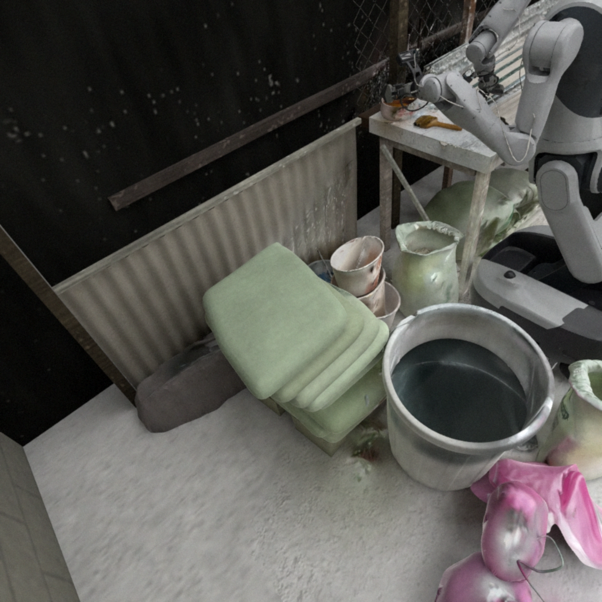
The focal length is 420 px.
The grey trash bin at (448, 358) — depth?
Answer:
Somewhere near 1.52 m.
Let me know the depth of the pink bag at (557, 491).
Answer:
That's 1.36 m.
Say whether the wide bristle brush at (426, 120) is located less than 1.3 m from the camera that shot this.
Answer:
no
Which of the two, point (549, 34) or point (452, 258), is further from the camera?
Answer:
Point (452, 258) is deeper.
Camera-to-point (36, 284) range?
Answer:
Roughly 1.42 m from the viewpoint.
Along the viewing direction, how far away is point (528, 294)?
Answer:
It's about 1.74 m away.
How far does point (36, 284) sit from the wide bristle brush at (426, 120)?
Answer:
They're about 1.72 m apart.
